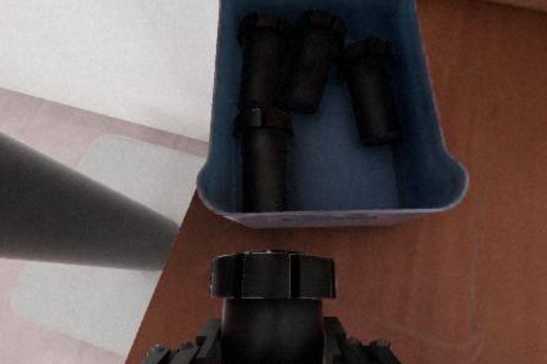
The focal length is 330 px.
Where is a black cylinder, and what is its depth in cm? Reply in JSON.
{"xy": [306, 53], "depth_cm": 31.6}
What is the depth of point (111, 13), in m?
0.63
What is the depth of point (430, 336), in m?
0.27
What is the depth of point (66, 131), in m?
1.21
